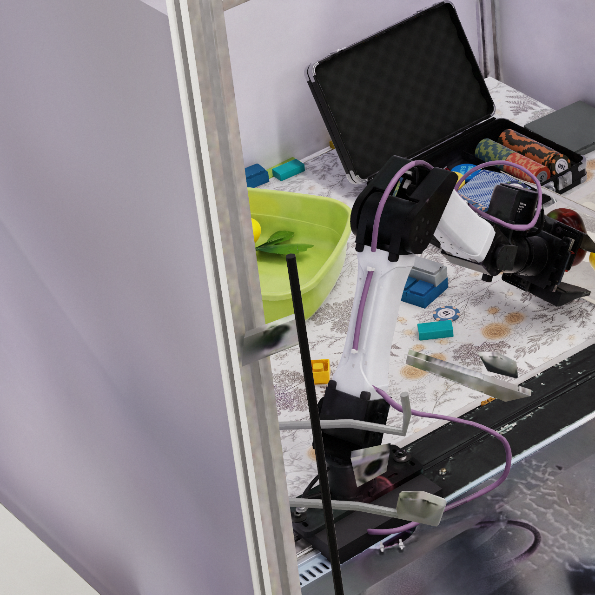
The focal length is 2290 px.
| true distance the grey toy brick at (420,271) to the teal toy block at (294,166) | 43 cm. |
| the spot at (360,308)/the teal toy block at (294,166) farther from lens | The teal toy block at (294,166). |
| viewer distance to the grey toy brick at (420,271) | 343 cm. |
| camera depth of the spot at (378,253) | 292 cm. |
